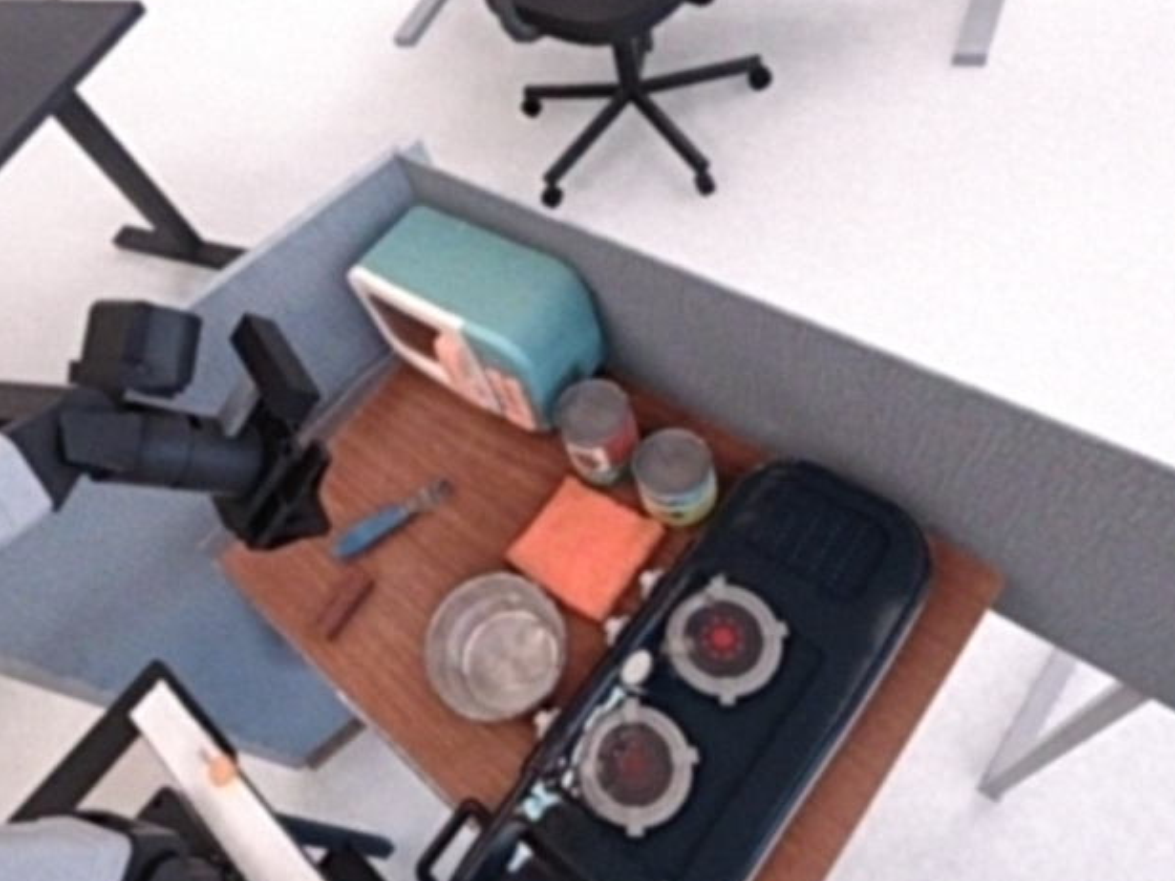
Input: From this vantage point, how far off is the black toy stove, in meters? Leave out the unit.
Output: 0.566
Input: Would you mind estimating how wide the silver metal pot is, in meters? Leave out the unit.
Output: 0.118
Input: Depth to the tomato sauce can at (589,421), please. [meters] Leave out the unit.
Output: 0.703
